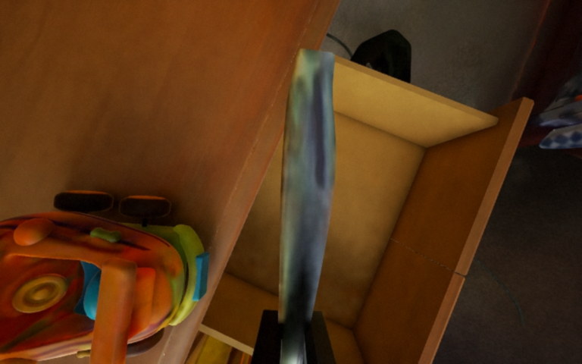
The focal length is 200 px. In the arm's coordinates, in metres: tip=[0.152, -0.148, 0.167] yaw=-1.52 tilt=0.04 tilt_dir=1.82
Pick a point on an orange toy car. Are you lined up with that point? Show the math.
Orange toy car: at (48, 258)
Spot straight below the gripper: (296, 223)
Gap right in the image ~ -0.130 m
Gap up in the image ~ 0.016 m (measured parallel to the ground, though from here the point appears below the landing spot)
Image right, in the arm's axes = (cos(yaw), sin(yaw)) = (cos(-1.52), sin(-1.52)) = (0.051, -0.999)
Image up, in the arm's axes = (-sin(yaw), cos(yaw)) = (0.999, 0.051)
Move = gap right * image right + gap up * image up = -0.130 * (0.051, -0.999) + 0.016 * (0.999, 0.051) = (0.009, 0.131) m
Goal = tip + move = (0.152, -0.148) + (0.009, 0.131) = (0.161, -0.017) m
Length of the move = sqrt(0.009**2 + 0.131**2) = 0.131 m
Lined up (within 0.02 m)? 0.131 >= 0.02, so no
